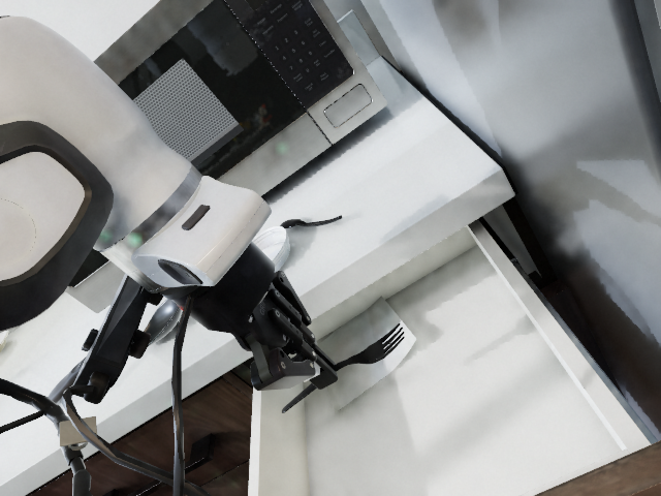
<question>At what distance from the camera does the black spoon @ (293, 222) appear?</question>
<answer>Roughly 0.601m.</answer>
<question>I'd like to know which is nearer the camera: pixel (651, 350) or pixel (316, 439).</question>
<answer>Pixel (651, 350).</answer>
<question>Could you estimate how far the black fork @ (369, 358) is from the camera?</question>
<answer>Roughly 0.420m.</answer>
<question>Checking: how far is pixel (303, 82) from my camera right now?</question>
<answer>Roughly 0.621m.</answer>
